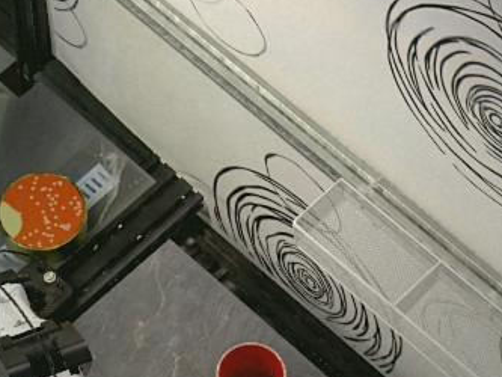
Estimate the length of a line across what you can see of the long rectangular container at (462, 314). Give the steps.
Physical span ~ 9.2 cm
Opposite edges: (437, 366), (492, 301)
Span in pixels = sqrt((492 - 437)**2 + (366 - 301)**2) = 85 px
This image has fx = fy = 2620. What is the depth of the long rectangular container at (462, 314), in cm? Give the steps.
Distance from the camera = focal length * physical span / span in pixels = 2620 * 9.2 / 85 = 283.6 cm
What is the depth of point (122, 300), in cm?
326.3
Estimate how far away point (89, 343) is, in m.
3.235
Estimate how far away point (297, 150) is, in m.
2.937
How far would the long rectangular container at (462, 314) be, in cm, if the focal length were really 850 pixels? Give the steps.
Distance from the camera = focal length * physical span / span in pixels = 850 * 9.2 / 85 = 92.0 cm
